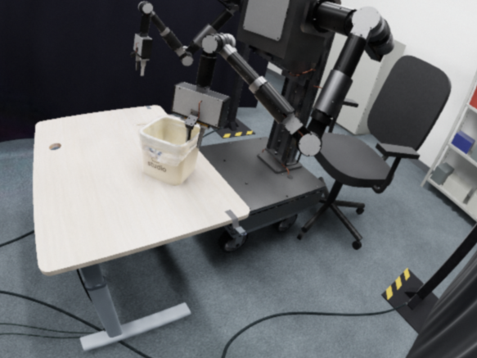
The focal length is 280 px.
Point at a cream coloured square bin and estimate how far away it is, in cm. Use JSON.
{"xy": [177, 177], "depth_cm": 83.3}
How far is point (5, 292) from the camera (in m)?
0.887
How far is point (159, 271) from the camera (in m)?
1.224
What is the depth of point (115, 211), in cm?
71.4
